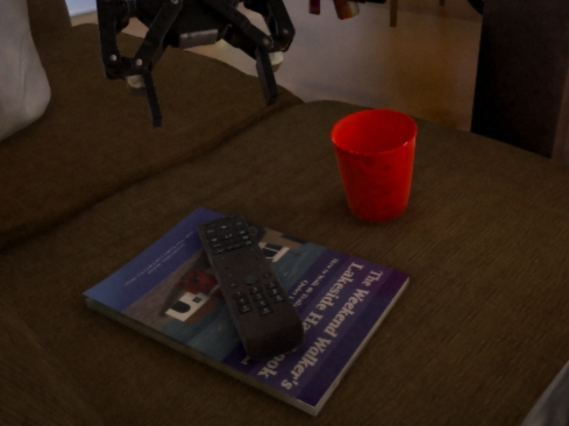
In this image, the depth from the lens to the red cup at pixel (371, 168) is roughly 0.542 meters.
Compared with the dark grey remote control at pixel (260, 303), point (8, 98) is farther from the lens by 0.278 meters.
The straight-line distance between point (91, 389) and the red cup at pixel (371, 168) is 0.284 meters.
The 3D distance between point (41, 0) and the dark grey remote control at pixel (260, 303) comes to 0.897 meters.
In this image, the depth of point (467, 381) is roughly 0.440 meters.
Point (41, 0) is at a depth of 1.132 meters.
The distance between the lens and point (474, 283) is 0.513 meters.
